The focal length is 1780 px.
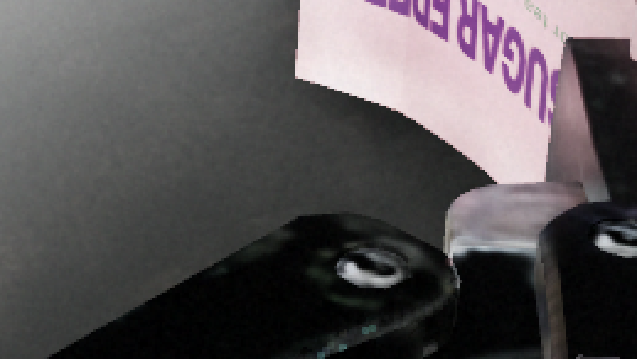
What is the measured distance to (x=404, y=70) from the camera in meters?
0.218

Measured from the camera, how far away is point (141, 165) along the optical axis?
0.785 ft

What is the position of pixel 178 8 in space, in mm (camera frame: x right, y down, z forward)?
(-18, -22, 228)

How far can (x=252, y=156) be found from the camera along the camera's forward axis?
0.780ft

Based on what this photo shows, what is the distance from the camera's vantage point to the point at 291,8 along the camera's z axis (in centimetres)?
22.8

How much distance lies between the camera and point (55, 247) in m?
0.246

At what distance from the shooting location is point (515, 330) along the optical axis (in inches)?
4.96

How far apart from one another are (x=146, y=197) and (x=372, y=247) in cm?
12.1

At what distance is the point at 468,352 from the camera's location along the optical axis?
12.3cm

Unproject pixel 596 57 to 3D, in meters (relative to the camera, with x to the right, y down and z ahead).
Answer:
(0.025, -0.011, 0.161)

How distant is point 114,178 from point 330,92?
32 millimetres

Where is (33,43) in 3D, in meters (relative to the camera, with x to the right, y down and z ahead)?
(-0.037, -0.018, 0.231)

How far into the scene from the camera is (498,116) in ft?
0.664

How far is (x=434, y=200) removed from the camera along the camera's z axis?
24.0cm
